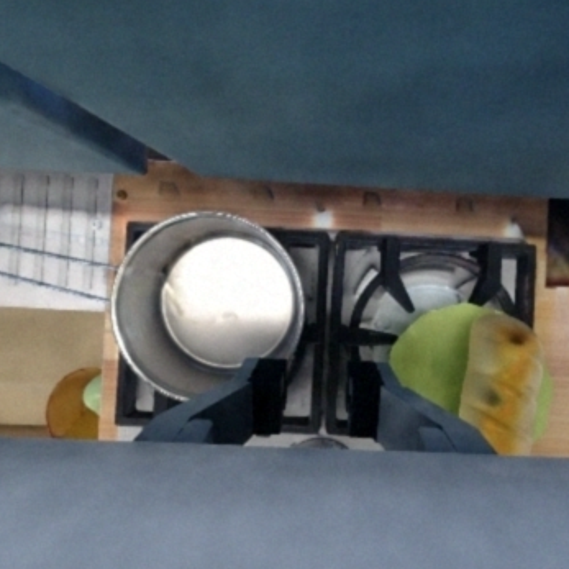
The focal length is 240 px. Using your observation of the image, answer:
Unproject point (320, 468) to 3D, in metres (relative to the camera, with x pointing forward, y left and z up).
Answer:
(0.035, -0.007, -0.027)

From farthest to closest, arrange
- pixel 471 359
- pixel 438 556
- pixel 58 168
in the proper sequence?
pixel 58 168
pixel 471 359
pixel 438 556

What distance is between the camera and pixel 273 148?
9.4 cm

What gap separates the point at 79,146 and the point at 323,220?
0.13 metres

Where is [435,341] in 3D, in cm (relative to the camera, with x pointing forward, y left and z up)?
(13.4, -9.6, -3.5)

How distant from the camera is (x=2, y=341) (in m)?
0.33

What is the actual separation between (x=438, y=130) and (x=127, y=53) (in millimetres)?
80

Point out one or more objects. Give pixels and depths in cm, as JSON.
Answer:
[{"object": "silver pot", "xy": [182, 282], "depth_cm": 16.3}]

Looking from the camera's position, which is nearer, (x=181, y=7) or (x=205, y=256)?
(x=181, y=7)

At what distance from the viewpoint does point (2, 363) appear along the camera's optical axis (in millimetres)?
332

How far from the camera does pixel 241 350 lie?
0.16m

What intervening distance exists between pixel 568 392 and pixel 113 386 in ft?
1.12

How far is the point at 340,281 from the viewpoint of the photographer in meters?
0.16

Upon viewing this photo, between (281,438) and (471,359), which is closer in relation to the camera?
(471,359)

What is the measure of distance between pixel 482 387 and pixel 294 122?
5.80 inches

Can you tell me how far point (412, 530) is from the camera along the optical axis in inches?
1.04

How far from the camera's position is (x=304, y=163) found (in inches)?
4.13

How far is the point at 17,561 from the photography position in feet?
0.10
